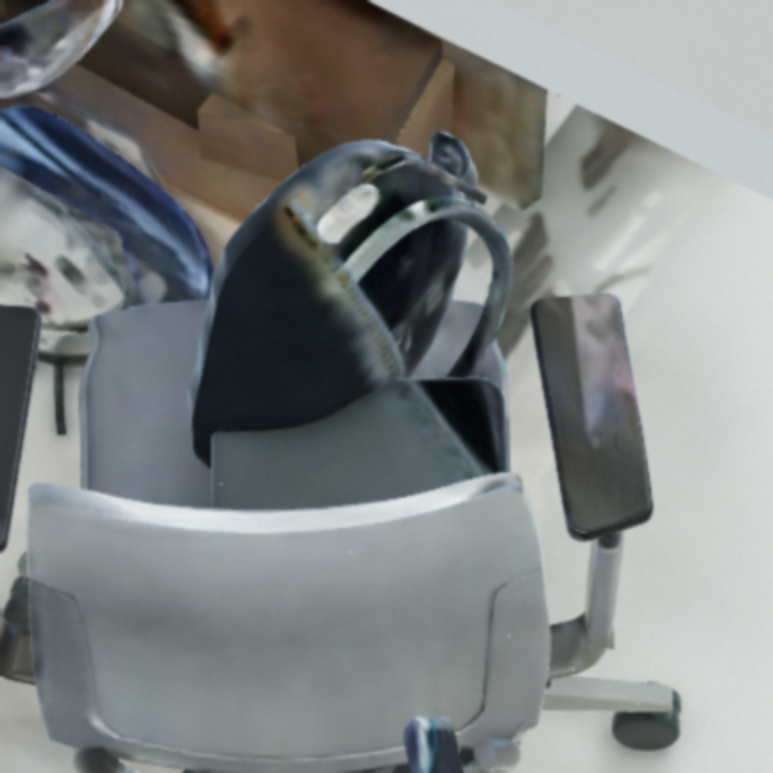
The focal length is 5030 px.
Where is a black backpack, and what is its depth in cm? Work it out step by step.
Position in the image: (299, 344)
Endpoints: (200, 337), (508, 306)
Apparent span = sqrt((508 - 200)^2 + (337 - 306)^2) = 310 px
Physical span ≈ 28.2 cm
Depth = focal length * physical span / apparent span = 5030 * 28.2 / 310 = 457.6 cm
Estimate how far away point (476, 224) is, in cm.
443.6
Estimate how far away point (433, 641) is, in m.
4.473
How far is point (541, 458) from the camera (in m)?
5.309
